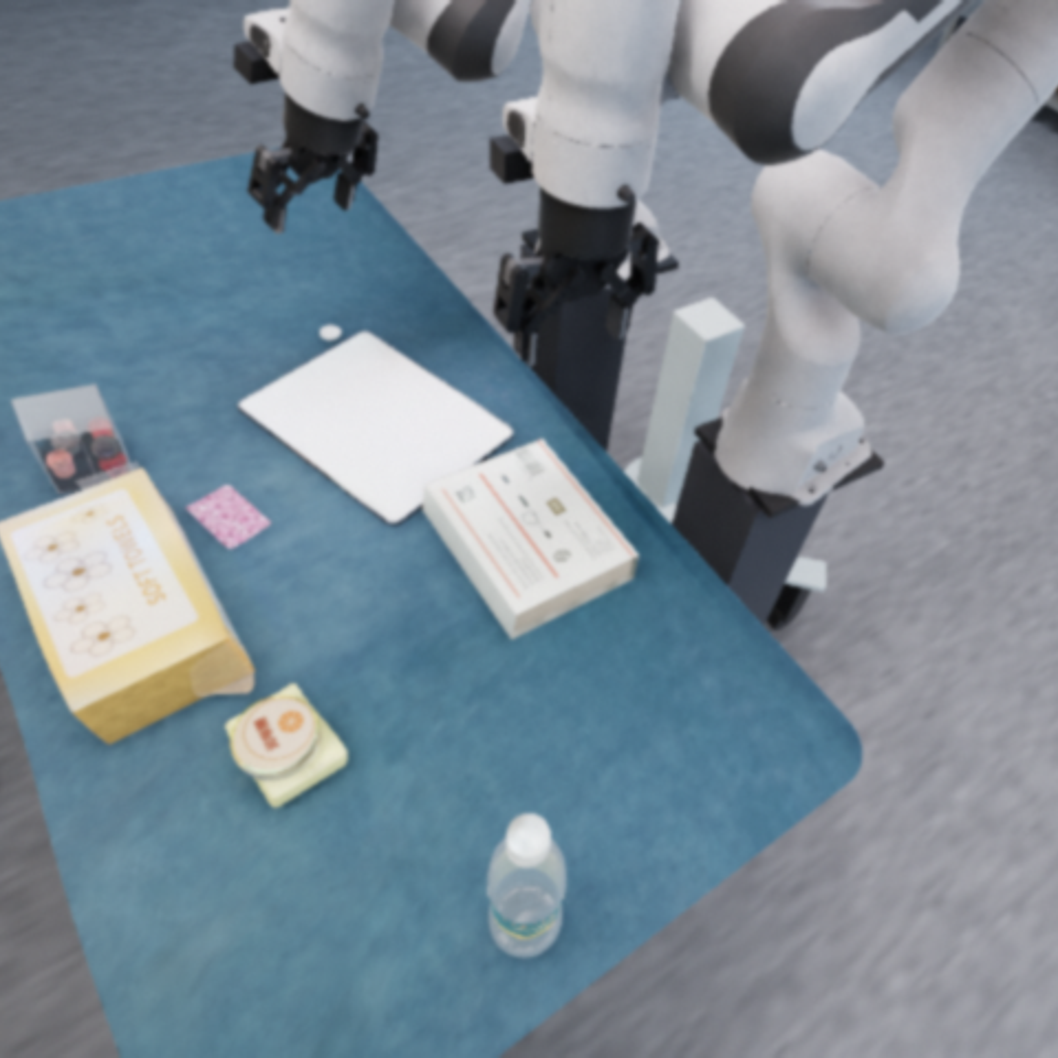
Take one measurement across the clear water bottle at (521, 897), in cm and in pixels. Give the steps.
Physical size: about 5.6 cm
Edge pixels: (489, 897), (564, 897)
Size in pixels = 564 - 489 = 75 px
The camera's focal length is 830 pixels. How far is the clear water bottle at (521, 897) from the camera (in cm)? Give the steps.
Distance from the camera = focal length * physical size / size in pixels = 830 * 5.6 / 75 = 62.0 cm
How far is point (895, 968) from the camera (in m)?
1.43
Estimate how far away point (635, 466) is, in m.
1.59
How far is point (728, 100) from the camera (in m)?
0.53
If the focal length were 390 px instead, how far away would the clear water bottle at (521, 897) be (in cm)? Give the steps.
Distance from the camera = focal length * physical size / size in pixels = 390 * 5.6 / 75 = 29.1 cm
